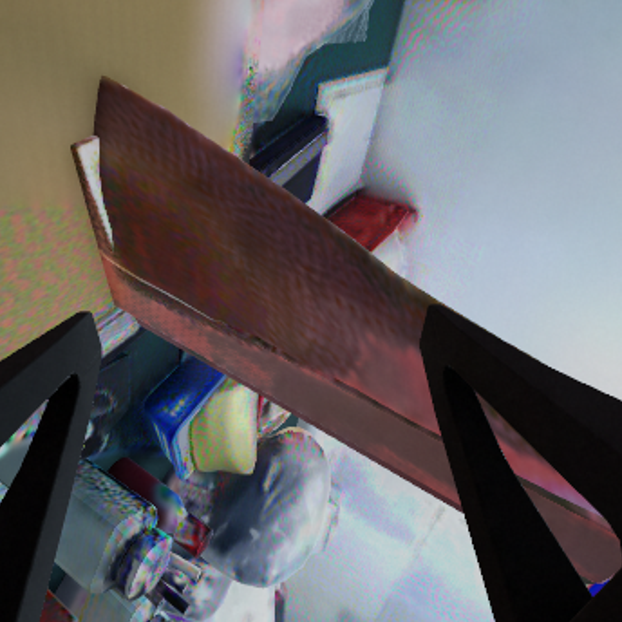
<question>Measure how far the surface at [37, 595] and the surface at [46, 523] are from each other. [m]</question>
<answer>About 0.012 meters apart.</answer>
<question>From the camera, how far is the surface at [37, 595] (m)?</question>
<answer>About 0.087 meters.</answer>
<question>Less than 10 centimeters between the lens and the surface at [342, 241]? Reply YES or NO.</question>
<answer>NO</answer>
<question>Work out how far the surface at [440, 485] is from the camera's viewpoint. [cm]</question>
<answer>Estimated at 22.1 centimeters.</answer>
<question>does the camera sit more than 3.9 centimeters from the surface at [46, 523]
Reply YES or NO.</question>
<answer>YES</answer>
